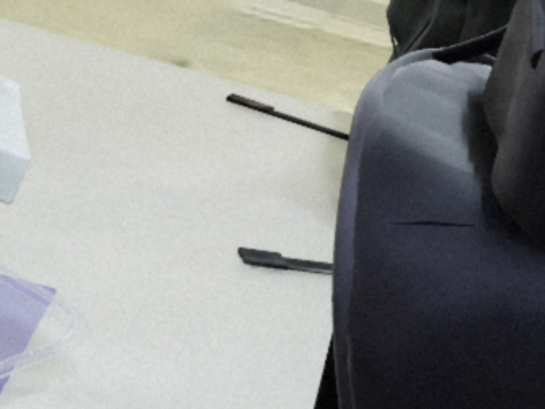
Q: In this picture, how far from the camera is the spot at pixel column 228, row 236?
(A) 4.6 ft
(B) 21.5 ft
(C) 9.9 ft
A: (A) 4.6 ft
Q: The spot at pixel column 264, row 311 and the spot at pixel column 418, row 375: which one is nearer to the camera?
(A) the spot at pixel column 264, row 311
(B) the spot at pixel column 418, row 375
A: (B) the spot at pixel column 418, row 375
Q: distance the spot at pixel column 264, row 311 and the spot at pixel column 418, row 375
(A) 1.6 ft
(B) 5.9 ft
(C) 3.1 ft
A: (C) 3.1 ft
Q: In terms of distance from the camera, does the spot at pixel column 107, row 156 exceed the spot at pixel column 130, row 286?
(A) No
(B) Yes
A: (B) Yes
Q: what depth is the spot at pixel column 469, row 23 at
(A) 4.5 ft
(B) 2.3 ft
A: (A) 4.5 ft
